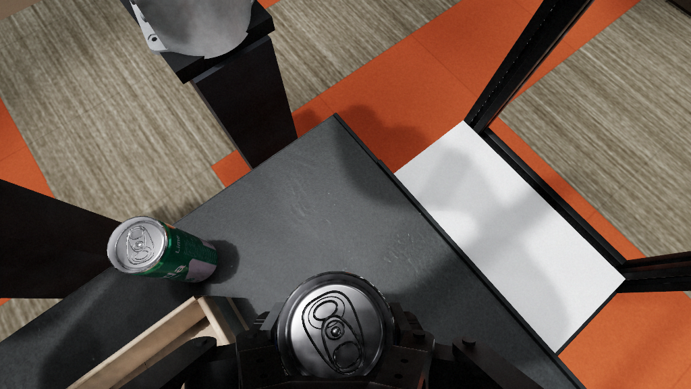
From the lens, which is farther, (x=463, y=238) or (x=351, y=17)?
(x=351, y=17)

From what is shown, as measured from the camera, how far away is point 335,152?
46.5 centimetres

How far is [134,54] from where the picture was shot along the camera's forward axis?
4.477 ft

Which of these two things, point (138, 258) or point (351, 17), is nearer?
point (138, 258)

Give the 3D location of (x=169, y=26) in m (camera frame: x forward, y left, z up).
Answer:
(0.446, 0.240, 0.229)

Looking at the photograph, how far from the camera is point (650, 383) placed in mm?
1003

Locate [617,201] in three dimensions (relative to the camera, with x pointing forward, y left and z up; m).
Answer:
(1.184, -0.983, -0.026)

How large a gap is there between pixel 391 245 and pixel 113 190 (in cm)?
117.3

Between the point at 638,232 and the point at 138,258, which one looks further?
the point at 638,232

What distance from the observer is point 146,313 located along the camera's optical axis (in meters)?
0.396

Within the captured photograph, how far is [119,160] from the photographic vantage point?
1215 mm

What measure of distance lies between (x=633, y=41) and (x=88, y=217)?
81.57 inches

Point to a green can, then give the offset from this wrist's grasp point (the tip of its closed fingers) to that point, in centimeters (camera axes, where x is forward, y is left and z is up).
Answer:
(188, 261), offset (16.0, 15.6, 0.0)

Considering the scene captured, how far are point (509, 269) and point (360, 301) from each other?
345 mm

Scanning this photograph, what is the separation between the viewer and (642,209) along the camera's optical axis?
1.175 meters

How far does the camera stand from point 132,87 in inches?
51.75

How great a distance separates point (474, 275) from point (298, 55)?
123.2 cm

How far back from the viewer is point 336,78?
1337 millimetres
